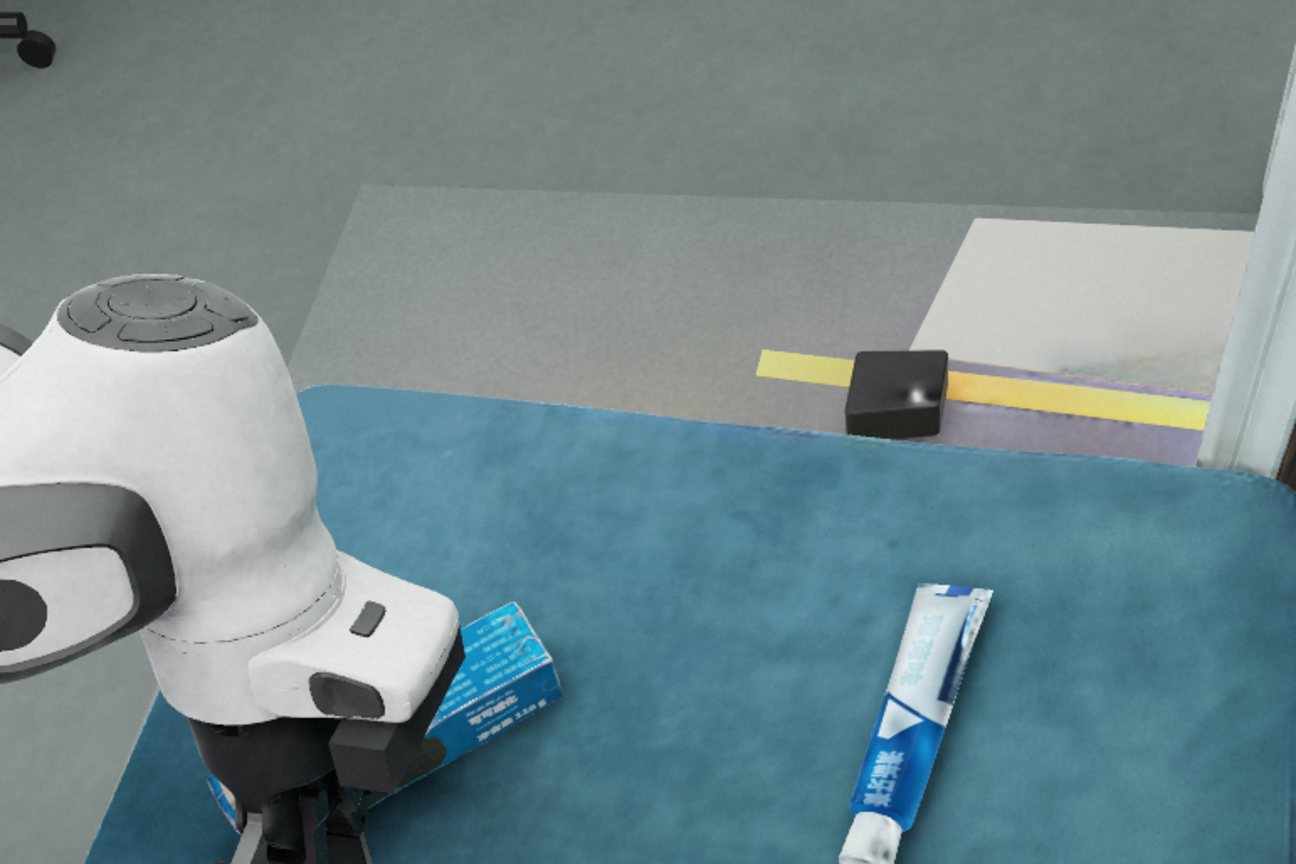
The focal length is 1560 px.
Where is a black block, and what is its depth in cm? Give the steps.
Position in the image: (879, 385)
Edge pixels: (847, 395), (945, 395)
Apparent size = 945 - 847 = 98 px
Actual size ~ 11.6 cm
Distance from the camera = focal length * actual size / apparent size = 1560 * 11.6 / 98 = 184.7 cm
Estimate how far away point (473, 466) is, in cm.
103.6
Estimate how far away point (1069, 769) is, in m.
0.86
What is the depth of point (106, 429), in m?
0.56
